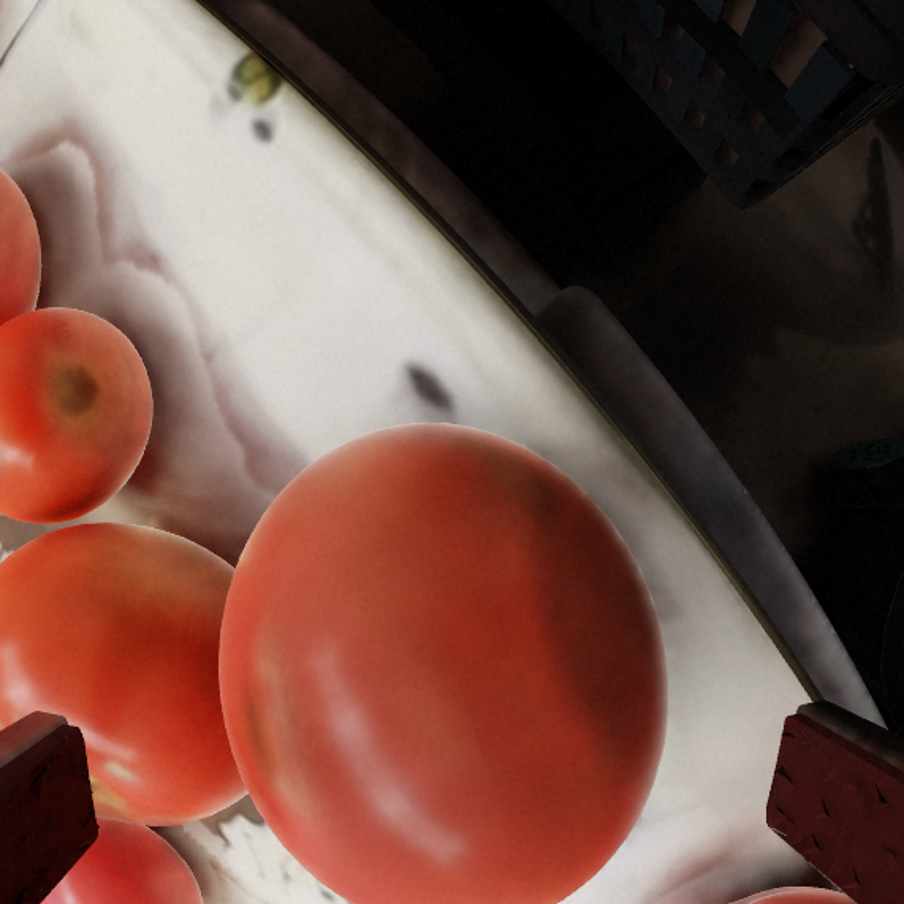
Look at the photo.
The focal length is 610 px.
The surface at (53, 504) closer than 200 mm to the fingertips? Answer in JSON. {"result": true}
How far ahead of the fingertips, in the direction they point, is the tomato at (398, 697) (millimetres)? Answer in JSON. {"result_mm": 12}
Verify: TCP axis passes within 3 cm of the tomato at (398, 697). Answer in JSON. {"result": true}
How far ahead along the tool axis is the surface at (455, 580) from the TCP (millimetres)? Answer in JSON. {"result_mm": 16}
